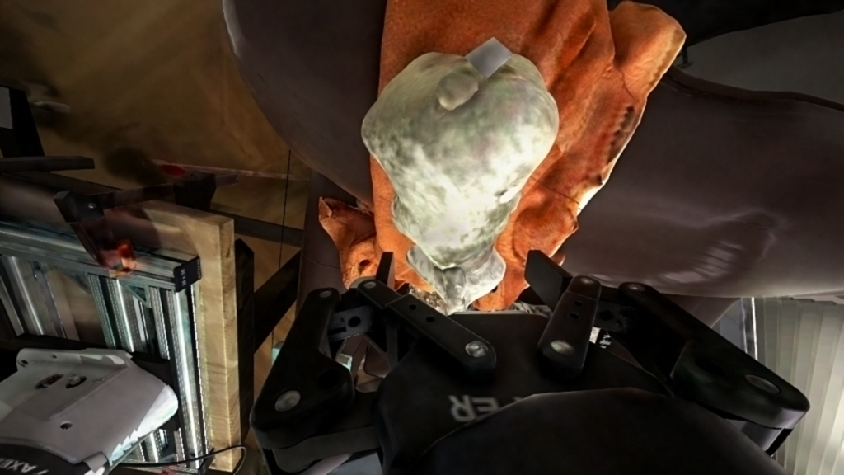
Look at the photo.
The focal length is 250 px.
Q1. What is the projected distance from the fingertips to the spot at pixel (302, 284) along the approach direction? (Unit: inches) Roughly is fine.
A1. Around 11in to go.

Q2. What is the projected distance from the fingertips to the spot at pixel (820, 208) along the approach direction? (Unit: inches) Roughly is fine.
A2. Around 2in to go.

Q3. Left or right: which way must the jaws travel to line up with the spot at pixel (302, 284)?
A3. From what I can see, left.

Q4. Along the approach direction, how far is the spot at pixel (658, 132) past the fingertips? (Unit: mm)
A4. Close to 65mm.

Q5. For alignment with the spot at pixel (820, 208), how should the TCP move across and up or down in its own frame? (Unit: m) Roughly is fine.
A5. Shift 0.33m right and 0.02m up.

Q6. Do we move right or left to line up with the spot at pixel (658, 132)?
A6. For the spot at pixel (658, 132), it's right.

